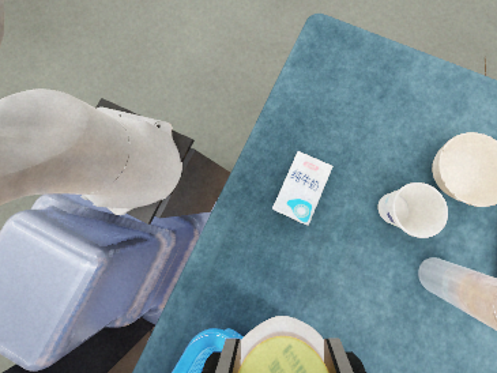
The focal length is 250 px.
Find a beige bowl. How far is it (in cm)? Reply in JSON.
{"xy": [475, 181], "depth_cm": 44.1}
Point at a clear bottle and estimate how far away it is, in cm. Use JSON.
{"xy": [445, 279], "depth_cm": 35.5}
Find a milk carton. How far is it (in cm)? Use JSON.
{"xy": [308, 169], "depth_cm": 41.9}
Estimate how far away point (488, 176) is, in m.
0.431
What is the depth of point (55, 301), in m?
0.400
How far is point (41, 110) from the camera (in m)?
0.236
